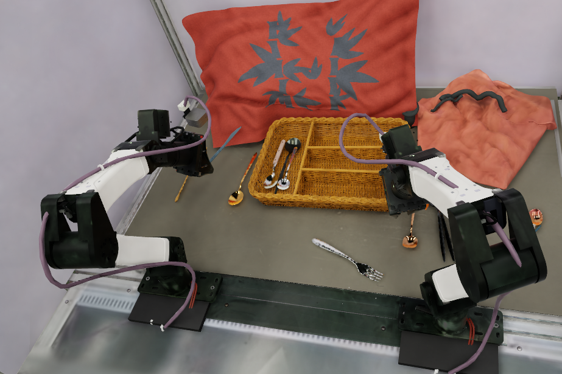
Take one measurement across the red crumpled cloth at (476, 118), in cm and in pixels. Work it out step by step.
True size ≈ 30.5 cm
Edge pixels: (437, 94), (531, 153)
Size in pixels = √((531 - 437)² + (153 - 94)²) = 111 px
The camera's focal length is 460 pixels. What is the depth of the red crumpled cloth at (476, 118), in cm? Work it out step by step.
Depth = focal length × true size / size in pixels = 460 × 30.5 / 111 = 126.4 cm
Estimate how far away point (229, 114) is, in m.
1.351
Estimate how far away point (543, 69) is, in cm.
133.7
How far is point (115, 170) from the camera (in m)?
0.824
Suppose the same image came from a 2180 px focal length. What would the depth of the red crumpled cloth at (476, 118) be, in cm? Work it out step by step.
Depth = focal length × true size / size in pixels = 2180 × 30.5 / 111 = 599.0 cm
